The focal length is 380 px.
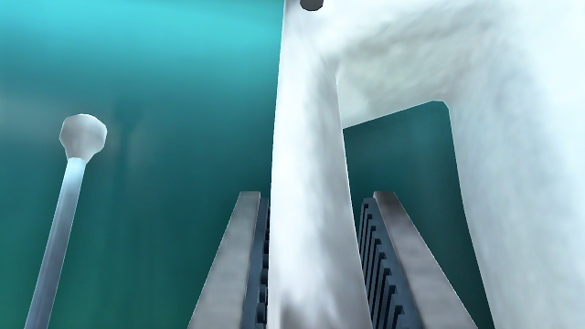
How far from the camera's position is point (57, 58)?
16.3cm

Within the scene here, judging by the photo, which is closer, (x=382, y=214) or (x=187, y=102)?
(x=382, y=214)

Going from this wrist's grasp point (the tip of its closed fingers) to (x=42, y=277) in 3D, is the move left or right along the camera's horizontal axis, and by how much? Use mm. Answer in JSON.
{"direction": "left", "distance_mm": 68}

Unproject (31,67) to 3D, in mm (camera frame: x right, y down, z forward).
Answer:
(-111, -42, 161)

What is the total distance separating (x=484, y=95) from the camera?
0.099m

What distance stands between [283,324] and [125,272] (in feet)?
0.280

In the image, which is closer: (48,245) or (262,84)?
(48,245)

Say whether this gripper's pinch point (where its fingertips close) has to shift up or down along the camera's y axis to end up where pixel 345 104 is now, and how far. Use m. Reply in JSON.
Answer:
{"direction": "up", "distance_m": 0.036}

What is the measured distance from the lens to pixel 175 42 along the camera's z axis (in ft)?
0.543

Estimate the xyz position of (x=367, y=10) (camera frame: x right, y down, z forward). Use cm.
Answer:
(1.9, -3.9, 9.6)

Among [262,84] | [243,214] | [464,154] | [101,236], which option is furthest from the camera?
[262,84]

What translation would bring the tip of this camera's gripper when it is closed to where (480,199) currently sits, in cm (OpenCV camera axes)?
(4.4, -0.9, 0.7)

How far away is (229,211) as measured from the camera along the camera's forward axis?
13.9 cm

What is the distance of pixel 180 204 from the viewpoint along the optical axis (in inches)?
5.50

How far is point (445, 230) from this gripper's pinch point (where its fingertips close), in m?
0.065

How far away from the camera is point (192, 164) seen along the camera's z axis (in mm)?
145

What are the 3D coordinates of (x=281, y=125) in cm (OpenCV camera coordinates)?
(-0.3, -0.9, 8.3)

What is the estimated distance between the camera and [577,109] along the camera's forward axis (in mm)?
84

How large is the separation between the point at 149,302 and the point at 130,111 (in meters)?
0.075

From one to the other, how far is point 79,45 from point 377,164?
0.453ft

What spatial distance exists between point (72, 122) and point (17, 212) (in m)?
0.054

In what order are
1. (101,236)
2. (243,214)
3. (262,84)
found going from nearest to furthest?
(243,214), (101,236), (262,84)

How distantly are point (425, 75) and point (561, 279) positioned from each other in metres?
0.062

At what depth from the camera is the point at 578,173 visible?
0.257 ft

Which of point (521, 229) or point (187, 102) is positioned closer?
point (521, 229)

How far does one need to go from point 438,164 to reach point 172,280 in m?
0.106

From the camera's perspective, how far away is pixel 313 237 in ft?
0.240
